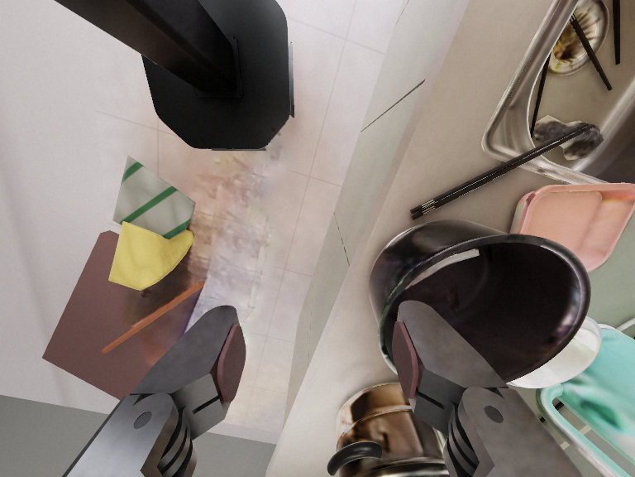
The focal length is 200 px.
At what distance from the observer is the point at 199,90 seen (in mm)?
713

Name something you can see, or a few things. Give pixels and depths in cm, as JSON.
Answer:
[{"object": "striped cloth", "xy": [162, 200], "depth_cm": 96.4}, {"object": "chopstick", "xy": [542, 151], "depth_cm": 26.1}, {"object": "yellow cloth", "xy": [136, 260], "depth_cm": 98.4}]

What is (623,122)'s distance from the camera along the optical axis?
16.01 inches

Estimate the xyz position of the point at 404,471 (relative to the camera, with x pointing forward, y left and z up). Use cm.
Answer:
(31.1, -13.9, -37.1)

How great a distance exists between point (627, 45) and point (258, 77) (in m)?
0.91

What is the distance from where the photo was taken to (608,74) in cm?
40.2

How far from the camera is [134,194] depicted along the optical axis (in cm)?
97.1

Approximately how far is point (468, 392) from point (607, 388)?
494 mm

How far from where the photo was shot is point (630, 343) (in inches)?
12.92

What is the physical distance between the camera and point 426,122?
26.0cm

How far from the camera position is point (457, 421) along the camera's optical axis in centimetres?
7.4

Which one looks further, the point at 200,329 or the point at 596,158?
the point at 596,158

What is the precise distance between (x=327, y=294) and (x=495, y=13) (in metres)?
0.62

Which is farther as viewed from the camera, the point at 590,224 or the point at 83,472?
the point at 590,224

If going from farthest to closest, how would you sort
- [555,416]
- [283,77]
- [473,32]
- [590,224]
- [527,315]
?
[283,77] → [555,416] → [590,224] → [527,315] → [473,32]

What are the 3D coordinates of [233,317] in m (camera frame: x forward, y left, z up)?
(0.115, 0.050, -0.047)

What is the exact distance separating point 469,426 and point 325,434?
0.64 meters

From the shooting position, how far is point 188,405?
0.273ft
